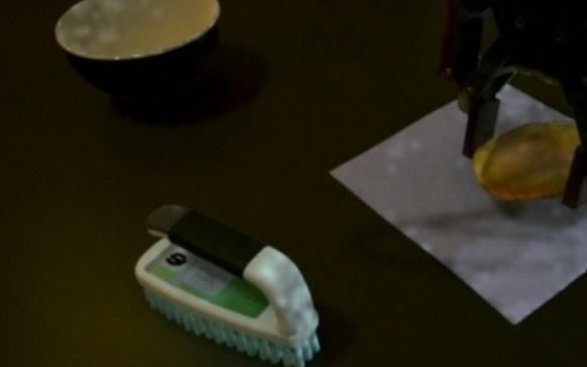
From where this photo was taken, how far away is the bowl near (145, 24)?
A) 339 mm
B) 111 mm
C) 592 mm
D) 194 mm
C
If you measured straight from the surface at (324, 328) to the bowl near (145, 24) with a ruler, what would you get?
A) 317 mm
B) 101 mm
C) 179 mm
A
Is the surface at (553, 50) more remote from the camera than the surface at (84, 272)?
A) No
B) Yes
A
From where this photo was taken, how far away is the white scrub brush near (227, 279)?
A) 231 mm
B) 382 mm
B
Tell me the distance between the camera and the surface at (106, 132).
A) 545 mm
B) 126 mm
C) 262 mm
A
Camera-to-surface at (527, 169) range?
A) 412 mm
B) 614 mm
A
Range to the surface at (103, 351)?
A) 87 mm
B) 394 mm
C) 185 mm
B
